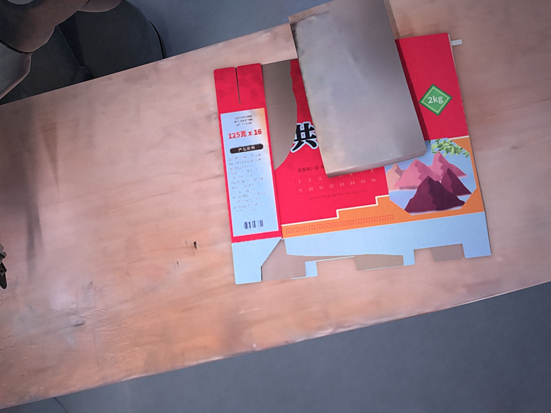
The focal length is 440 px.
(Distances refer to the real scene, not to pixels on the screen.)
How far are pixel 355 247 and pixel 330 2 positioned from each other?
0.446 metres

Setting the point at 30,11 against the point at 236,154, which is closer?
the point at 30,11

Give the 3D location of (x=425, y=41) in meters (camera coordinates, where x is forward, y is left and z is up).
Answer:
(0.815, -0.276, 0.304)

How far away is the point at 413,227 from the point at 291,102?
1.059ft

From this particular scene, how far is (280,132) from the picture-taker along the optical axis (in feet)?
2.741

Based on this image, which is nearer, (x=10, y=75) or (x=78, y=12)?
(x=10, y=75)

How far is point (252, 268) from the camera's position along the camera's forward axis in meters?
0.803

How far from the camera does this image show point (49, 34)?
51.1 centimetres

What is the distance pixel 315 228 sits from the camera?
0.799 m

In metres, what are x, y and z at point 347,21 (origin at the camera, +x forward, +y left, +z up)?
(0.792, -0.129, 0.332)

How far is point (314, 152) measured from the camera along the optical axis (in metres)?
0.821

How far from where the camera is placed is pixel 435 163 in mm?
790

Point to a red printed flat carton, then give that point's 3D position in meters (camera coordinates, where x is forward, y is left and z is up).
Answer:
(271, 192), at (0.817, 0.007, 0.026)

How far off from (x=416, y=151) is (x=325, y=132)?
15.7 centimetres

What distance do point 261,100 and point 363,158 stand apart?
23.3 cm

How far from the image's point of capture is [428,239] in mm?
777

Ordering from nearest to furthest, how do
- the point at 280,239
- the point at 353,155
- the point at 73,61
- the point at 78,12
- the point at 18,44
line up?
the point at 18,44
the point at 353,155
the point at 280,239
the point at 73,61
the point at 78,12

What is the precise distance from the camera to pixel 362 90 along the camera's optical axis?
2.528ft
